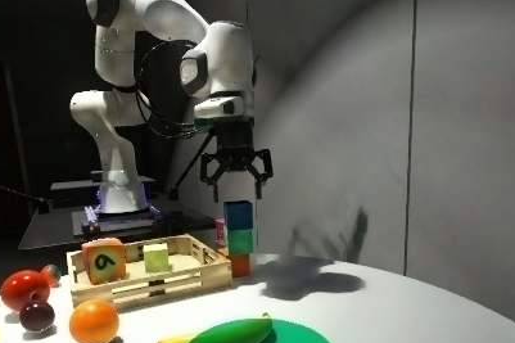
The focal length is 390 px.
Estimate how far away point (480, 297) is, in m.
1.185
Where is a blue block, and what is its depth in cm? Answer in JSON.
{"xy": [238, 217], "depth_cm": 80.3}
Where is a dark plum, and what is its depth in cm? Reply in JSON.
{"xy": [34, 320], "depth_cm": 60.9}
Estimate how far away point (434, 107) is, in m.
1.242
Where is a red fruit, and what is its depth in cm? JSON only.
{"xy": [18, 297], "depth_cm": 67.2}
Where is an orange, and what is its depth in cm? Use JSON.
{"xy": [87, 325], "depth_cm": 54.4}
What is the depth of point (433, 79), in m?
1.233
